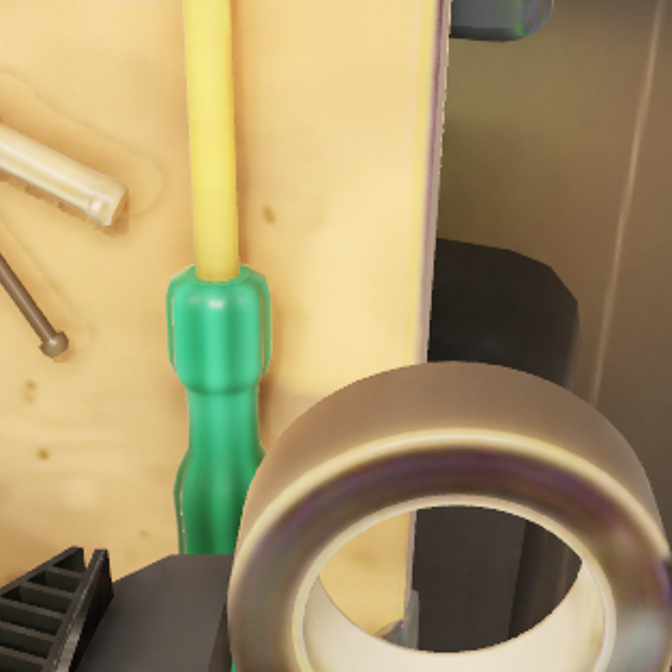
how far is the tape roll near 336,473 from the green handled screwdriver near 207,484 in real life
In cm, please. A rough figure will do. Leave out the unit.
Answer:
16
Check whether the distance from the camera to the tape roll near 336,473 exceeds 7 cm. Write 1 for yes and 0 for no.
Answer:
1
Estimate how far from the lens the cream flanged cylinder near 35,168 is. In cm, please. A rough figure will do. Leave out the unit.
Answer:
29
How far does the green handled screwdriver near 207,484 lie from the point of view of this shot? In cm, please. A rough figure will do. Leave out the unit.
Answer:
31
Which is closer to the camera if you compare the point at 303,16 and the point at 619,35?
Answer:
point at 303,16
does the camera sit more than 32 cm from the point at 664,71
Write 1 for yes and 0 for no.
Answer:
1
